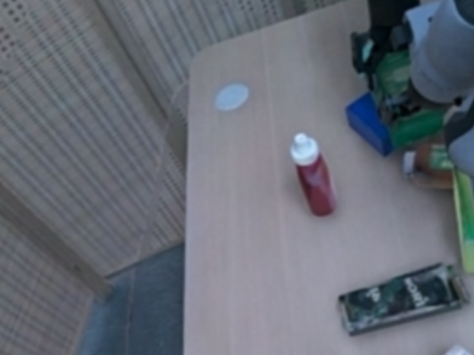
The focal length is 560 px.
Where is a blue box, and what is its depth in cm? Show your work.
Location: (369, 120)
Endpoints: (355, 101), (383, 156)
Size in the image = sqrt((383 - 355)^2 + (156 - 101)^2) = 62 px
Physical size ≈ 11.0 cm
Depth = focal length * physical size / size in the image = 560 * 11.0 / 62 = 99.4 cm
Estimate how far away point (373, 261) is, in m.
0.858
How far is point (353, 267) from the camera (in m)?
0.864
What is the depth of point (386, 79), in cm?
91.0
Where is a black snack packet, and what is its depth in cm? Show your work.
Location: (397, 292)
Endpoints: (343, 318), (463, 281)
Size in the image = sqrt((463 - 343)^2 + (318 - 281)^2) = 126 px
Physical size ≈ 17.6 cm
Depth = focal length * physical size / size in the image = 560 * 17.6 / 126 = 78.2 cm
